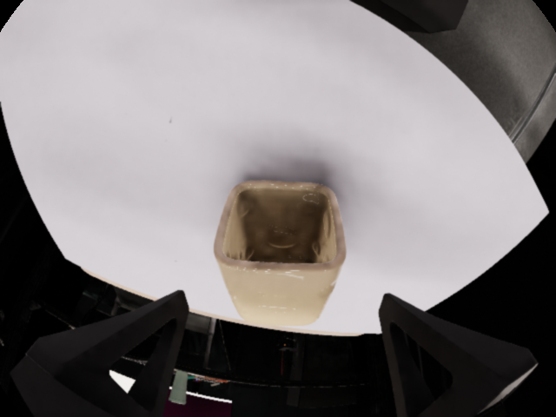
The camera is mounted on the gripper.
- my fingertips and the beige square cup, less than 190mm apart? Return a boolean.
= True
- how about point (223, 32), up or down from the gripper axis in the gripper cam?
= up
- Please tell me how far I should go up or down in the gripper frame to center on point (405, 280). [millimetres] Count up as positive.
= -125
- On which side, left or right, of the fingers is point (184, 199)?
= left
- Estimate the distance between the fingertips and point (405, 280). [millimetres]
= 281
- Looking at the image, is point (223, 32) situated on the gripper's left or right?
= left
